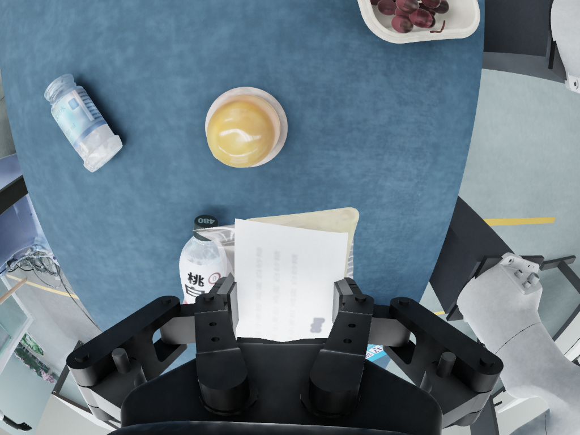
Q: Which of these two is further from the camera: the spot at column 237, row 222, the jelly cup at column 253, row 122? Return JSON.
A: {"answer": "jelly cup at column 253, row 122"}
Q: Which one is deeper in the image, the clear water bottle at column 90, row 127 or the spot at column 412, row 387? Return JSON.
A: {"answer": "clear water bottle at column 90, row 127"}
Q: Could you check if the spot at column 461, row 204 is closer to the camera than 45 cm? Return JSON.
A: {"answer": false}
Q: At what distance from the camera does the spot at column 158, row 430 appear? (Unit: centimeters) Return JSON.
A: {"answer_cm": 2.2}
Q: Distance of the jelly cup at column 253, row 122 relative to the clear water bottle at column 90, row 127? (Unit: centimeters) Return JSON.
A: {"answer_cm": 19.0}
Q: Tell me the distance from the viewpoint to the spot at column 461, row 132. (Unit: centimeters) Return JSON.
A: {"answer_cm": 27.2}
